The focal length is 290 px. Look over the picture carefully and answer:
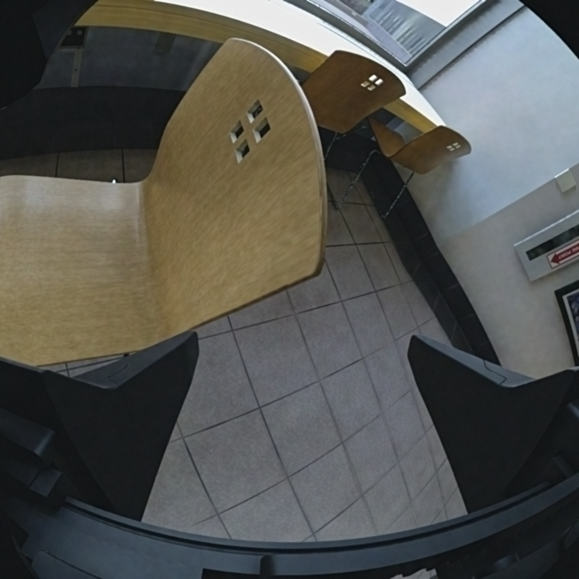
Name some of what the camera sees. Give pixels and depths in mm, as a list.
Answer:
- wooden chair (58,272): 398 mm

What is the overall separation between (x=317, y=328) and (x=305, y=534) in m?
0.896

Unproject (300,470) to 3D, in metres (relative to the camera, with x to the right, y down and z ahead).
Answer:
(0.042, 0.695, 0.955)

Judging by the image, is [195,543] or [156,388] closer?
[195,543]

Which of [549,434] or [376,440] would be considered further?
[376,440]

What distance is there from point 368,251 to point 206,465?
142.5 centimetres

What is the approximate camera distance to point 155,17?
1.468 ft

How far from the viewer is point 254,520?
783 millimetres

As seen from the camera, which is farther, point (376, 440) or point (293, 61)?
point (376, 440)

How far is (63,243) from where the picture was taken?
1.370ft

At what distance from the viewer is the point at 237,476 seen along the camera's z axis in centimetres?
82.7

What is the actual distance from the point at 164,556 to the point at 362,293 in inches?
60.63

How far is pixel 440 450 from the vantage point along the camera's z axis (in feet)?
4.699

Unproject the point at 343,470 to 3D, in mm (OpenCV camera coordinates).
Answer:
(231, 771, 1049)

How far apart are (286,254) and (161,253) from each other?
0.328 metres

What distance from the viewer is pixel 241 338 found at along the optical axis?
1043 millimetres

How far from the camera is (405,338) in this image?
1.591 m

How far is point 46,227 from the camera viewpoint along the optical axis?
1.314 feet
